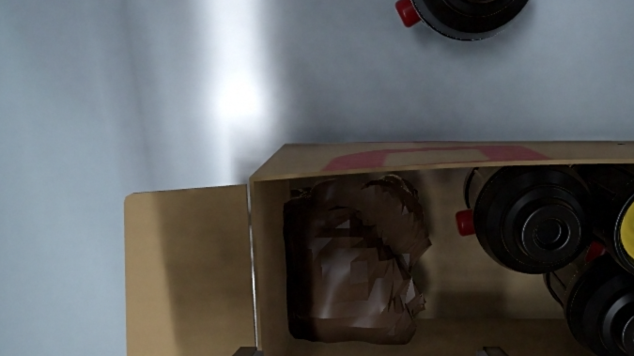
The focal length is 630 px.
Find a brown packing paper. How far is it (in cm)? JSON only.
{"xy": [350, 224], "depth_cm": 23.5}
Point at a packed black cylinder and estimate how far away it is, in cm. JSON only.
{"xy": [557, 204], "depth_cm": 19.1}
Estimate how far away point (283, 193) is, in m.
0.24
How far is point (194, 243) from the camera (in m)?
0.18
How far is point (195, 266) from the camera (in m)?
0.18
